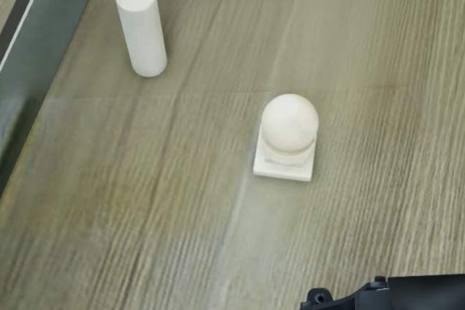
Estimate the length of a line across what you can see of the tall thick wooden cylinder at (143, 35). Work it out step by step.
True size ≈ 2.8 cm
Edges: (125, 39), (162, 33)
Size in pixels = √((162 − 125)² + (39 − 33)²) = 37 px
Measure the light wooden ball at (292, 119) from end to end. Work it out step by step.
True size ≈ 4.0 cm
Edges: (269, 142), (310, 102)
Size in pixels = √((310 − 269)² + (142 − 102)²) = 57 px
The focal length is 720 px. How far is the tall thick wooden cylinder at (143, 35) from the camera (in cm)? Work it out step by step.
Distance from the camera = focal length × true size ÷ size in pixels = 720 × 2.8 ÷ 37 = 54.5 cm
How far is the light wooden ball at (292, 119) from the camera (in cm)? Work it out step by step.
Distance from the camera = focal length × true size ÷ size in pixels = 720 × 4.0 ÷ 57 = 50.5 cm
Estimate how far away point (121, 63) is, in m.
0.597
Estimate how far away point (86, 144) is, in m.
0.565
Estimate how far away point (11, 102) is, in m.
0.581
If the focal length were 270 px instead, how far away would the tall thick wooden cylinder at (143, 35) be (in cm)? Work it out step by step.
Distance from the camera = focal length × true size ÷ size in pixels = 270 × 2.8 ÷ 37 = 20.4 cm
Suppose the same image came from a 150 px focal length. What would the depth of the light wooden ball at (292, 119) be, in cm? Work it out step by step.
Distance from the camera = focal length × true size ÷ size in pixels = 150 × 4.0 ÷ 57 = 10.5 cm
